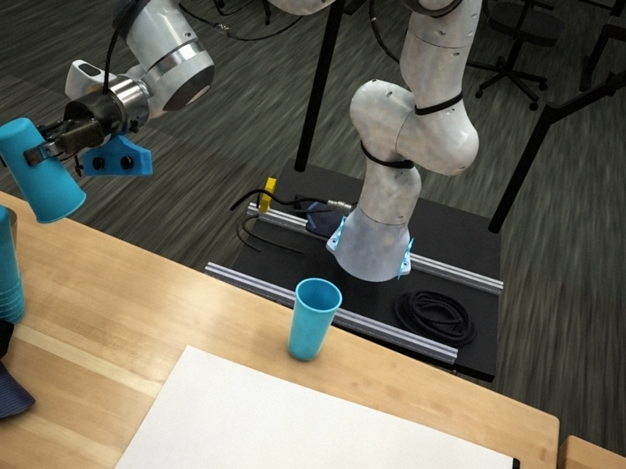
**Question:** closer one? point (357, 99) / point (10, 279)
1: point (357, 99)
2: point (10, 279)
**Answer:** 2

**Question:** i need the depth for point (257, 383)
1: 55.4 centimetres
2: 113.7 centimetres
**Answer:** 2

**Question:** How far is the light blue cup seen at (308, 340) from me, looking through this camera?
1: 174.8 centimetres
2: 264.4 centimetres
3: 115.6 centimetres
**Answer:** 3

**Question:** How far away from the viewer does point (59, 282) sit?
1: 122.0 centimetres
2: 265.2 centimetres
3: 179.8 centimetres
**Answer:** 1

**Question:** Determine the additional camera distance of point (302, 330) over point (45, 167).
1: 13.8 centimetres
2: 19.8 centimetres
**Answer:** 2

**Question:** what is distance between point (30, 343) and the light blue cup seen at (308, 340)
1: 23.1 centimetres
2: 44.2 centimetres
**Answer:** 2

